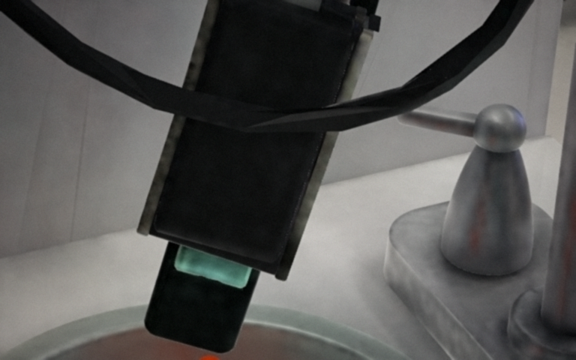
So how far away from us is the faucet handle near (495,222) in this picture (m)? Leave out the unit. 0.570
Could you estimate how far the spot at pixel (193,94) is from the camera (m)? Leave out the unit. 0.312
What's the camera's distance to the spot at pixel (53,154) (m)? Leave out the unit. 0.592
